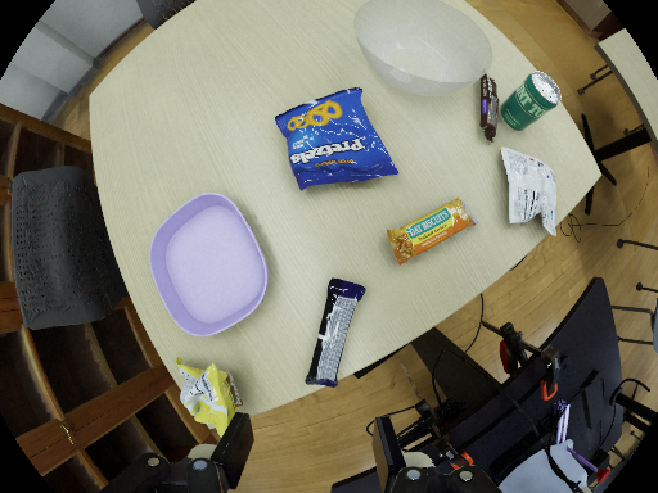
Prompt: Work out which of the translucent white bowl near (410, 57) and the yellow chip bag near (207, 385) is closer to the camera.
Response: The yellow chip bag is closest.

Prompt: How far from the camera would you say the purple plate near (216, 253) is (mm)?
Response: Its depth is about 339 millimeters.

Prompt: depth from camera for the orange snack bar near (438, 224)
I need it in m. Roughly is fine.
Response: The orange snack bar near (438, 224) sits about 0.29 meters away.

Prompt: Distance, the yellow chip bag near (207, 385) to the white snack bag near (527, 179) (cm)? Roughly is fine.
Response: 51 centimeters or so.

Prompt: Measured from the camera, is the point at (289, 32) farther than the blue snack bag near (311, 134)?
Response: Yes

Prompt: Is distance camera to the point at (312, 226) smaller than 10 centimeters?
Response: No

